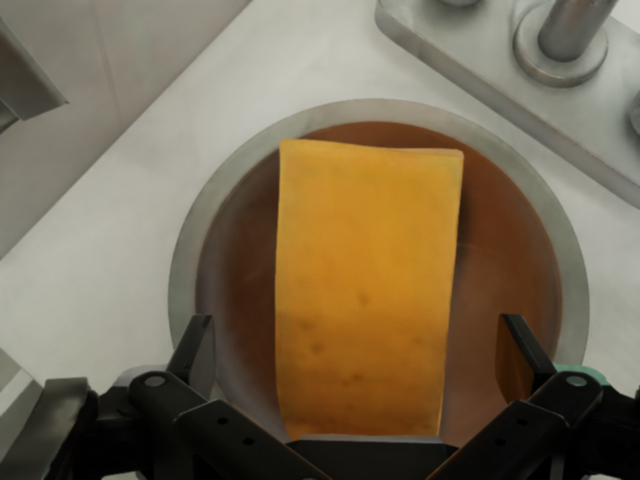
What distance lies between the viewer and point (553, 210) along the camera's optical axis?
274 mm

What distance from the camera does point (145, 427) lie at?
156 mm

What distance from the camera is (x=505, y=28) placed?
0.281m

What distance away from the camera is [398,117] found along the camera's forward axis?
0.937ft

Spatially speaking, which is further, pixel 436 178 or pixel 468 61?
pixel 468 61

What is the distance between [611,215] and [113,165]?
0.673 feet

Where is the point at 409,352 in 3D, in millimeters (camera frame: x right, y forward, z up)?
(27, 207, -34)

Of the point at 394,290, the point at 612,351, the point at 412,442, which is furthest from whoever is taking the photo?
the point at 612,351

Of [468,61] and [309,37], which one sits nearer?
[468,61]

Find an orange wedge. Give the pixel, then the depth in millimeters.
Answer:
(359, 327), 209 millimeters

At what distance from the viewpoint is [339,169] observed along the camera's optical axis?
0.217 m

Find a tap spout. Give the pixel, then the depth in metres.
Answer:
(560, 43), 0.258 metres

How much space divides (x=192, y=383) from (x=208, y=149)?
0.447 feet

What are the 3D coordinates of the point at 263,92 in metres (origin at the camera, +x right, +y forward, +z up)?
(-0.024, 0.292, 0.064)

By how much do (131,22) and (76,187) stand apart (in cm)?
7.5

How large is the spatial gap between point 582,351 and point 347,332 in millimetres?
105

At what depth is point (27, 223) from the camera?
273mm

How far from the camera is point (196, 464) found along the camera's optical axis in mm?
139

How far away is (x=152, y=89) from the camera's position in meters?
0.286
